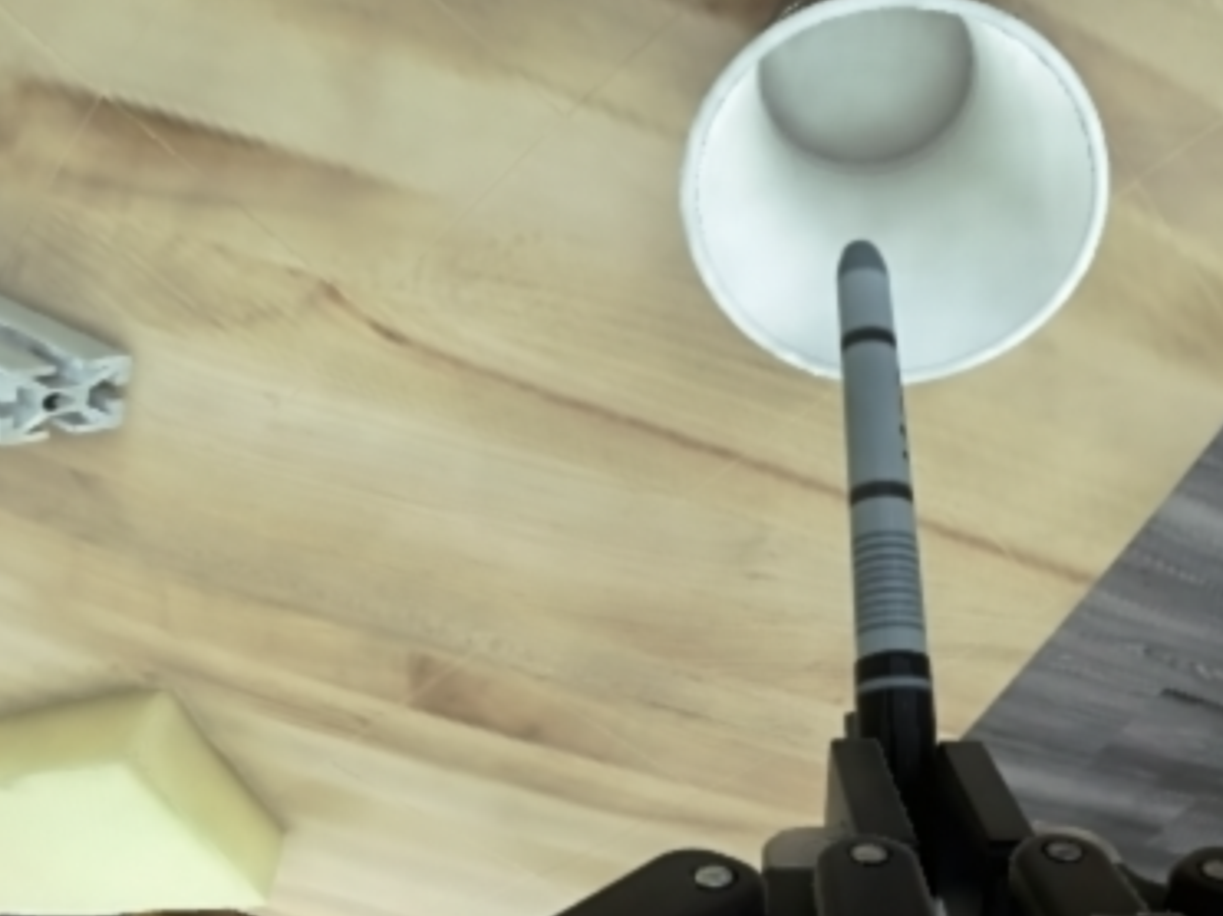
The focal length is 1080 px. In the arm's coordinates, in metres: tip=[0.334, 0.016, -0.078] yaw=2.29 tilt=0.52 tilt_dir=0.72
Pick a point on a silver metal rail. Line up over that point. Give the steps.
Silver metal rail: pixel (28, 360)
Going straight down, the gripper lands at: (897, 744)
Error right in the picture ≈ -0.281 m
Error up in the picture ≈ -0.041 m, ignoring height (the point only appears above the landing spot because of the viewpoint)
Picture right, in the arm's axes = (cos(yaw), sin(yaw)) = (cos(2.29), sin(2.29)) = (-0.659, 0.752)
Picture up, in the arm's axes = (-sin(yaw), cos(yaw)) = (-0.752, -0.659)
Move = error right · picture right + error up · picture up = -0.281 · (-0.659, 0.752) + (-0.041) · (-0.752, -0.659) = (0.216, -0.184) m
New position = tip + move = (0.334, 0.016) + (0.216, -0.184) = (0.550, -0.168) m
Distance to move = √(0.216² + (-0.184)²) = 0.284 m
Lined up already (within 0.02 m)? 0.284 ≥ 0.02, so no
